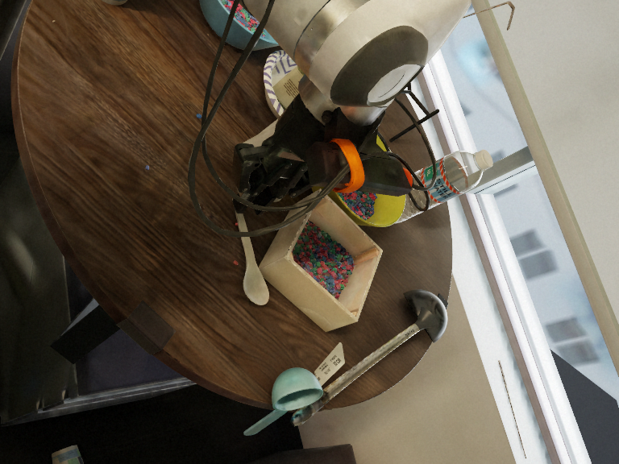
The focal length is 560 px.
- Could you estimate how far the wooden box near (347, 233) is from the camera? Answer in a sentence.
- Relative to the camera, the wooden box near (347, 233) sits at a depth of 79.6 cm.
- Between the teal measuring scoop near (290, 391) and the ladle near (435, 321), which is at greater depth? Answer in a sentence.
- Depth comparison of the teal measuring scoop near (290, 391) and the ladle near (435, 321): the farther is the ladle.
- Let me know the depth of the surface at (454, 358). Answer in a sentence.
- Looking through the camera, the surface at (454, 358) is about 137.0 cm away.
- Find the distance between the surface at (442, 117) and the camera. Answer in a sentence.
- The distance from the camera to the surface at (442, 117) is 157.2 cm.
